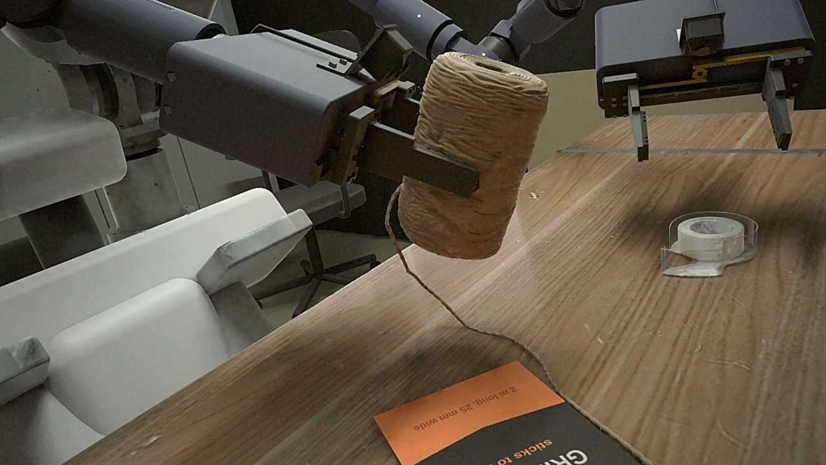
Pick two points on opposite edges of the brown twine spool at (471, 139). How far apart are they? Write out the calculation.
Physical span ~ 11.6 cm
Opposite edges: (437, 254), (496, 60)
Span in the image = sqrt((496 - 437)**2 + (254 - 60)**2) = 203 px
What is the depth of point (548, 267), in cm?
45.1
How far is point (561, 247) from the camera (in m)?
0.48
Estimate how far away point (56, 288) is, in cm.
58.3
